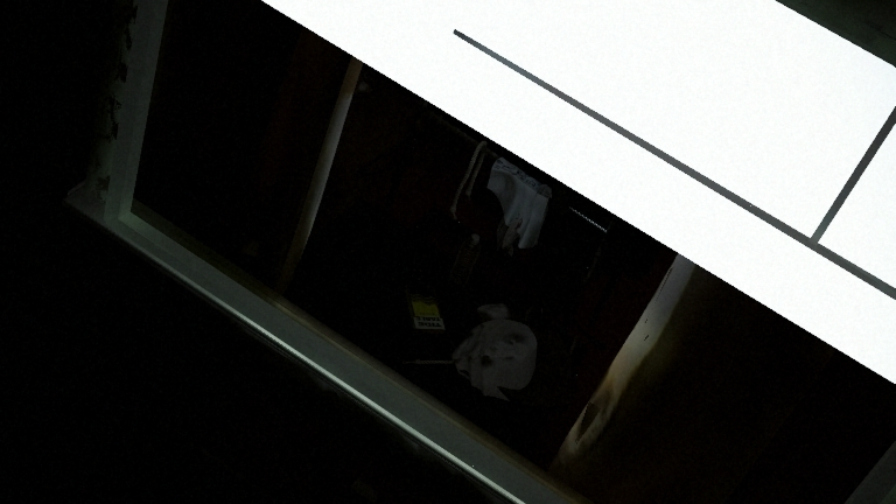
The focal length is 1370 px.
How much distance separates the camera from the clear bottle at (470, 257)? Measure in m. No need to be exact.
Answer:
Looks like 4.2 meters.
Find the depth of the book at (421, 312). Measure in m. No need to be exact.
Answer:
Estimated at 4.1 meters.
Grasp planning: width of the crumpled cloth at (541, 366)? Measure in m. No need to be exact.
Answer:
Looks like 0.4 meters.
